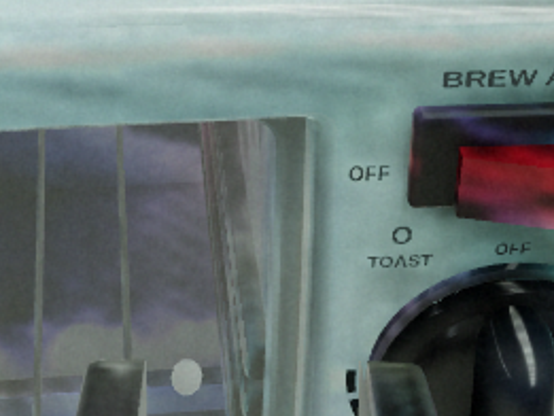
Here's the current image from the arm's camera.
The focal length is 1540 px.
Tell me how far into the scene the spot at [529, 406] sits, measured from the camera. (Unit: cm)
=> 20.6 centimetres
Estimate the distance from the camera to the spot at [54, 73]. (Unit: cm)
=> 18.5 centimetres
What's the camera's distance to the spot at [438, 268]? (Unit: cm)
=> 21.1 centimetres
